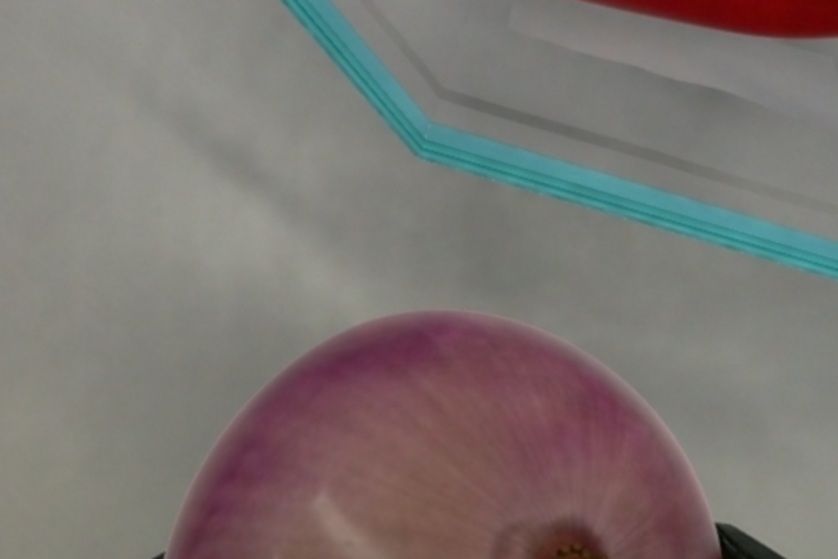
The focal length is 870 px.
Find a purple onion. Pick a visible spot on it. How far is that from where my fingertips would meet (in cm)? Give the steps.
Where the fingertips would meet: at (472, 513), depth ≈ 14.1 cm
Purple onion: at (410, 470), depth ≈ 10.3 cm
Forward = object depth − fingertip depth = 10.3 − 14.1 = -3.8 cm
Right of the fingertips ≈ -0.5 cm
Down from the fingertips ≈ -1.2 cm
Total distance = √(forward² + right² + down²) = √((-3.8)² + (-0.5)² + (-1.2)²) = 4.0 cm
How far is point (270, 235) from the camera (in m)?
0.28
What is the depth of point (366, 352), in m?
0.12
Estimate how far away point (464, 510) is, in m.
0.10
